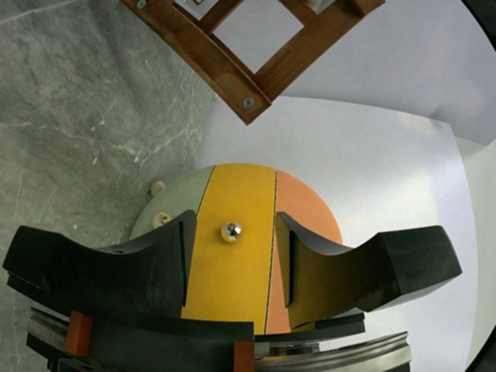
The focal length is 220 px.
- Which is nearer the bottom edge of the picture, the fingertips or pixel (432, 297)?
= pixel (432, 297)
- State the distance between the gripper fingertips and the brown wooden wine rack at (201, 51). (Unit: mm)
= 102
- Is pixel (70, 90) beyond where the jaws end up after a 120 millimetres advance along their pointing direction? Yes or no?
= no
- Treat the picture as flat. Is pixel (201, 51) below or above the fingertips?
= above
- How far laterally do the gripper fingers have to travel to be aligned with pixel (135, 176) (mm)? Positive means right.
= -136
